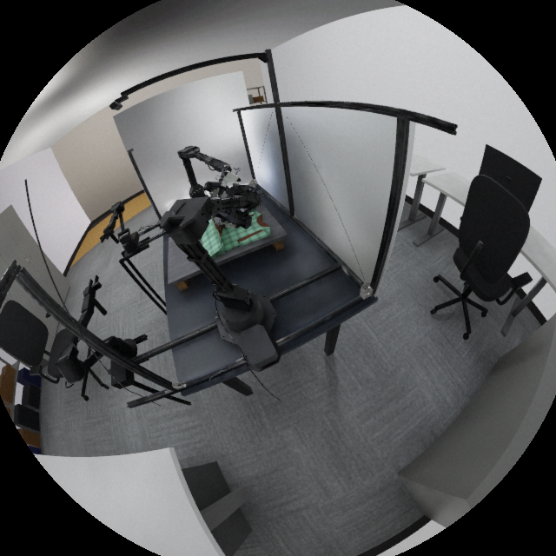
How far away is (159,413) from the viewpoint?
3.702ft

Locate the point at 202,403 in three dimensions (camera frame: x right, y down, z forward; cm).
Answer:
(-51.5, 86.0, 118.1)

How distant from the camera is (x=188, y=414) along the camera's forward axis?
1128 millimetres

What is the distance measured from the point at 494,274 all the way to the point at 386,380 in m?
0.946

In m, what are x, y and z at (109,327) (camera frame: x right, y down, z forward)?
(-1.846, 0.539, 1.716)

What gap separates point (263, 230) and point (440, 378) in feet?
4.910

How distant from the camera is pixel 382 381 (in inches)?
43.78

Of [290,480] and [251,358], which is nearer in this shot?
[251,358]

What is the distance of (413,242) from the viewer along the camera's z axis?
182.8cm

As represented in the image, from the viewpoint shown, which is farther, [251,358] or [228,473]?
[228,473]

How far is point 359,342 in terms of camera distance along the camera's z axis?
1.324 metres

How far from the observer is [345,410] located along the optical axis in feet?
3.431

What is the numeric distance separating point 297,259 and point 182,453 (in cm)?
144.5

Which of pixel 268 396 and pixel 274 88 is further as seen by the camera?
pixel 268 396

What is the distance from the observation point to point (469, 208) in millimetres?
807

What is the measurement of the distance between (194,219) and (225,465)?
4.562 feet

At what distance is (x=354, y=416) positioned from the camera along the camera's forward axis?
1007 millimetres
